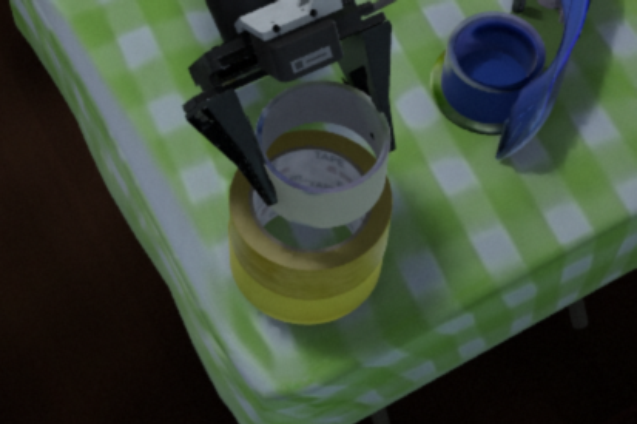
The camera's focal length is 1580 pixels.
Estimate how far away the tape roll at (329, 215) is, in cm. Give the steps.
Actual size ≈ 9.4 cm
Edges: (311, 80), (341, 224)
Size in pixels = √((341 - 311)² + (224 - 80)²) = 147 px
Distance from the camera = focal length · actual size / size in pixels = 1580 · 9.4 / 147 = 101.0 cm
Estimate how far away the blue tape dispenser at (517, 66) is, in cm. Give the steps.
Actual size ≈ 8.9 cm
Edges: (450, 33), (559, 87)
Size in pixels = √((559 - 450)² + (87 - 33)²) = 122 px
Distance from the camera = focal length · actual size / size in pixels = 1580 · 8.9 / 122 = 115.3 cm
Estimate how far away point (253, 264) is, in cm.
104.3
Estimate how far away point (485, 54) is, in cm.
119.8
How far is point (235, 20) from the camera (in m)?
0.975
